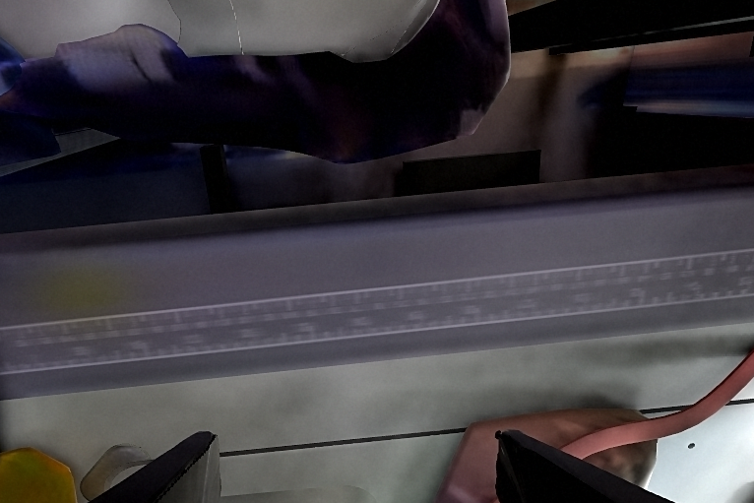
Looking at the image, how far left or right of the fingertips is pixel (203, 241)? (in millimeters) Maybe 58 mm to the left.
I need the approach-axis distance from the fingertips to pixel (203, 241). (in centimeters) 8.6 cm along the approach axis.
